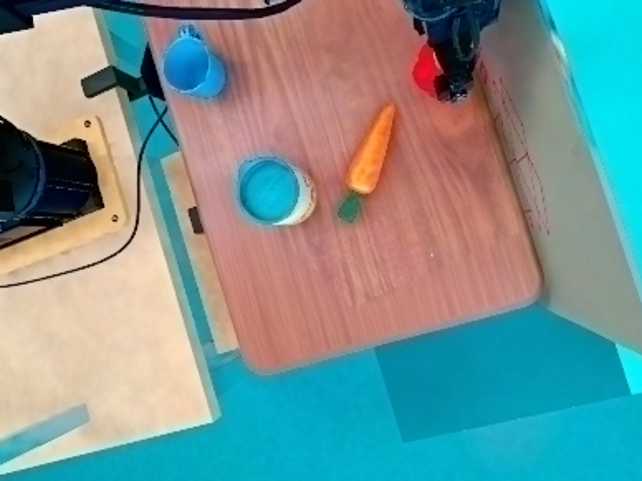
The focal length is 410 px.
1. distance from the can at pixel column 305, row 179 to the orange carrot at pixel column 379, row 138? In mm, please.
84 mm
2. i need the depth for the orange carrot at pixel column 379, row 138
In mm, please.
397 mm
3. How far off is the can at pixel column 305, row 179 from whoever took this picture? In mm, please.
415 mm
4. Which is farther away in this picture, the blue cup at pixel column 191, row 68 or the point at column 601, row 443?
The point at column 601, row 443
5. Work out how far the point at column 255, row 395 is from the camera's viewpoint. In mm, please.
1256 mm
